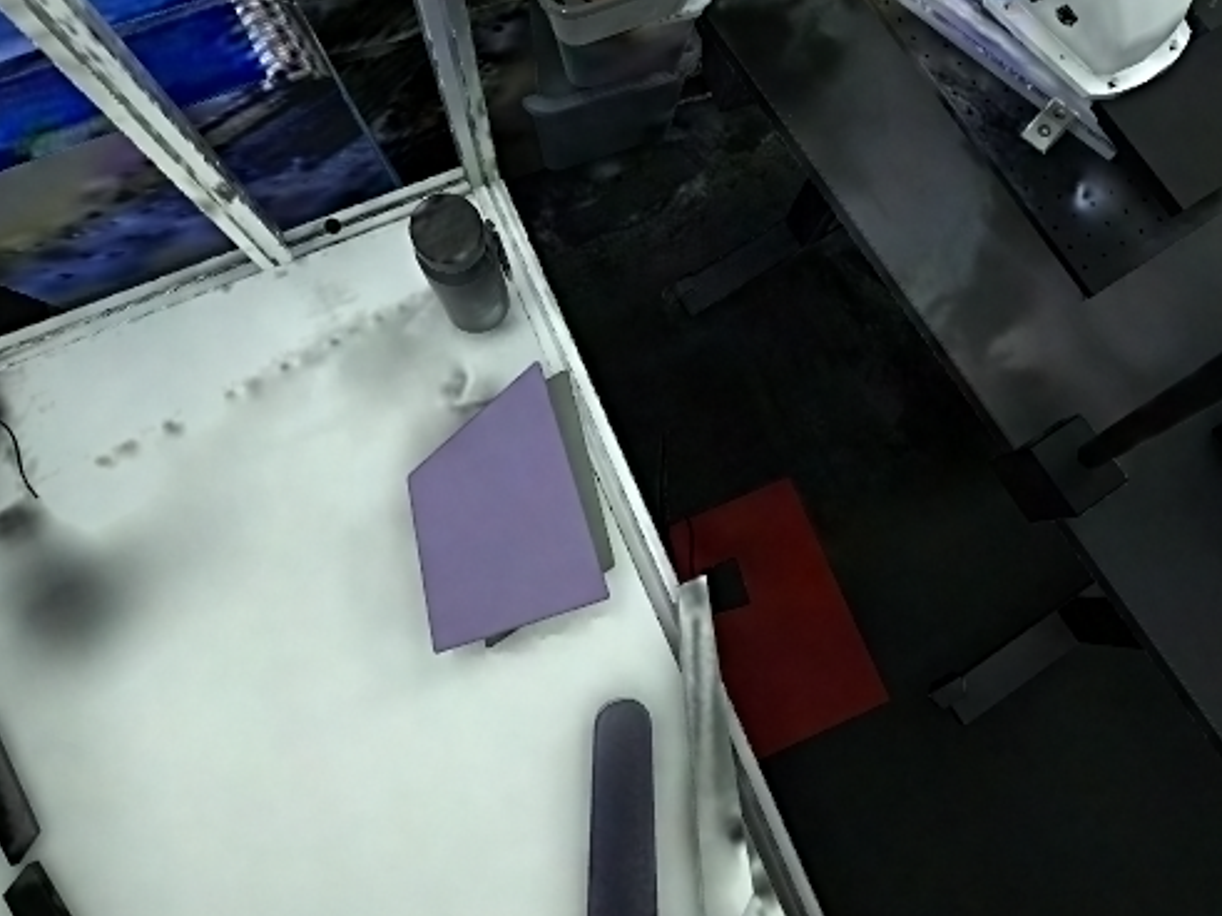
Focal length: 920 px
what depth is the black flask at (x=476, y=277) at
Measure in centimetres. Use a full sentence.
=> The estimated depth of the black flask at (x=476, y=277) from the camera is 89.9 cm.
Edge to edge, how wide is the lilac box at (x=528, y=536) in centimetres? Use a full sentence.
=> Measured across, the lilac box at (x=528, y=536) comes to 16.9 cm.
